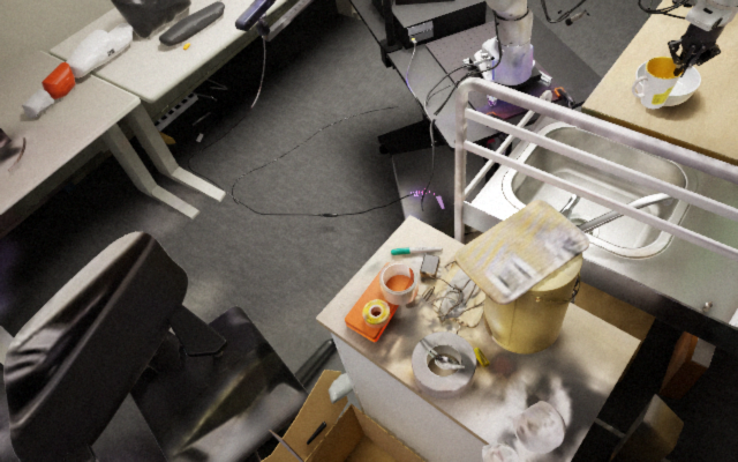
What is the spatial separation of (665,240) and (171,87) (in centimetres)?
200.9

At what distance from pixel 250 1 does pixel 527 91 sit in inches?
60.21

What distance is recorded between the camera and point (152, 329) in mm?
1737

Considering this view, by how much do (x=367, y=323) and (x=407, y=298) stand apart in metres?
0.114

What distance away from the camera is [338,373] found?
1794 mm

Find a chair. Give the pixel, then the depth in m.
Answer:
[83, 382], 1.601 m

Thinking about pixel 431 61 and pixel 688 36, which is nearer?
pixel 688 36

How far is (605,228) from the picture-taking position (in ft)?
5.342

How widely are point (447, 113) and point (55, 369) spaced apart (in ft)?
4.672

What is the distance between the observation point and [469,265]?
1090 mm

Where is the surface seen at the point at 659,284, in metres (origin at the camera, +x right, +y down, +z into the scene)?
(0.700, 0.129, 1.339)

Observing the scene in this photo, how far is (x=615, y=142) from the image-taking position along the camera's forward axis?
1.626 metres

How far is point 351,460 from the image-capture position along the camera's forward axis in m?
2.064

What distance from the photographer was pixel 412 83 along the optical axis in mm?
2021

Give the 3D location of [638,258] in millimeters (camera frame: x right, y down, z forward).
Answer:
(674, 68, 1388)

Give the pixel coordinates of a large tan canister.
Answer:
(537, 319)

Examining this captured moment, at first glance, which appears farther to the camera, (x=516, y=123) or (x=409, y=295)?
(x=516, y=123)

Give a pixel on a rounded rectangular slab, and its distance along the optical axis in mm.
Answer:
(457, 280), 1396 mm

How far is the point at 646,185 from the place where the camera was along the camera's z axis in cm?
105.2

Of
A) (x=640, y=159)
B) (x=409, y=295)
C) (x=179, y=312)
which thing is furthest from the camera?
(x=179, y=312)
